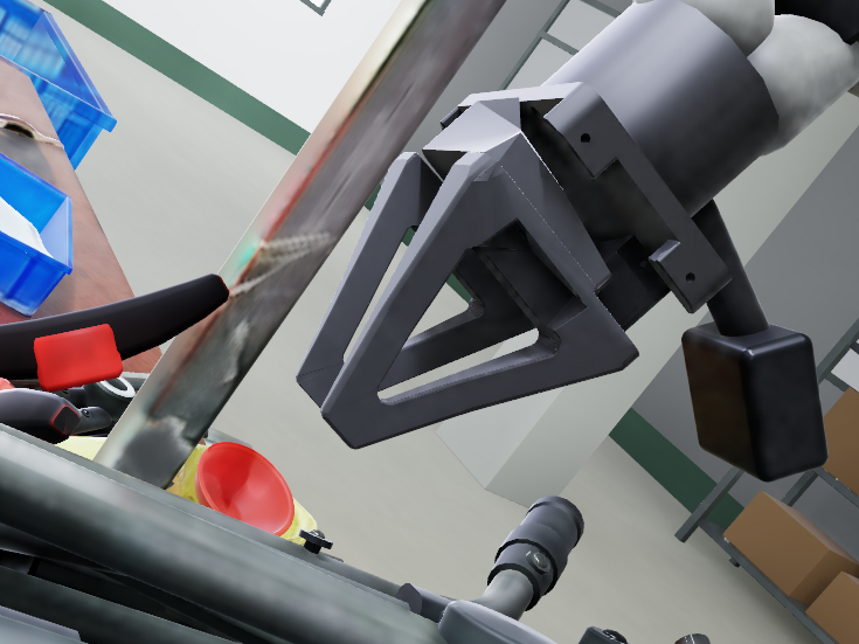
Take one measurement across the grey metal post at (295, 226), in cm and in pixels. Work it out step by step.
True span ≈ 4.3 cm
Endpoints: (263, 204), (331, 252)
Span in pixels = √((331 - 263)² + (252 - 204)²) = 83 px
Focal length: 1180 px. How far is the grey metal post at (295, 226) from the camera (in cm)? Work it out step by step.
Distance = focal length × true span / span in pixels = 1180 × 4.3 / 83 = 61.1 cm
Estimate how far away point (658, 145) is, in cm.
31.1
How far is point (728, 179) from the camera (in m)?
0.329
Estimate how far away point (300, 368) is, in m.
0.358
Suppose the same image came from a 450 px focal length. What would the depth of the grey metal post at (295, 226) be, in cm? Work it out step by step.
Distance = focal length × true span / span in pixels = 450 × 4.3 / 83 = 23.3 cm
